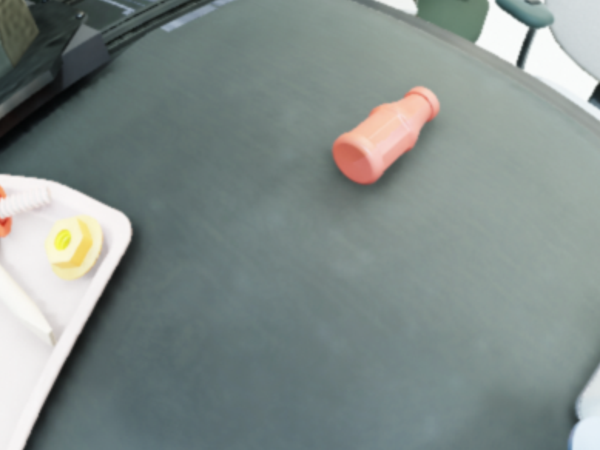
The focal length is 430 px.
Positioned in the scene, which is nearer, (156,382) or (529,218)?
(156,382)

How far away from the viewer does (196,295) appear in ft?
0.644

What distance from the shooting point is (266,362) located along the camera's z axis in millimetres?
177

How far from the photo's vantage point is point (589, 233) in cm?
21.7

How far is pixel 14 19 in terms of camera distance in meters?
0.248

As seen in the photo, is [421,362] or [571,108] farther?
[571,108]

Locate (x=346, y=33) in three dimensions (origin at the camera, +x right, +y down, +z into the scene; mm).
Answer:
(38, -161, 331)

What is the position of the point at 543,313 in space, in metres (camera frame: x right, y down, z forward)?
(0.124, 0.040, 0.188)

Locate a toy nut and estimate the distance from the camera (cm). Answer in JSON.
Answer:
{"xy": [73, 244], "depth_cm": 19.1}

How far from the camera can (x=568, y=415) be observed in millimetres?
157

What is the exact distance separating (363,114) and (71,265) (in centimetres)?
19.4

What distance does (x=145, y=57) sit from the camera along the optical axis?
0.320 m

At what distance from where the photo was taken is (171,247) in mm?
212

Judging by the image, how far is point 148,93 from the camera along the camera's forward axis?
0.951 feet

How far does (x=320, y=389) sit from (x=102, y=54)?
285 millimetres

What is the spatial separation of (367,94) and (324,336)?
173 millimetres

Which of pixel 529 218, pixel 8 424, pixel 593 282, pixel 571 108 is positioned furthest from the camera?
pixel 571 108

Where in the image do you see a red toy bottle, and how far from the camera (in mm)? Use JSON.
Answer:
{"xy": [394, 124], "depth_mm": 222}

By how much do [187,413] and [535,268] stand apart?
0.617 feet
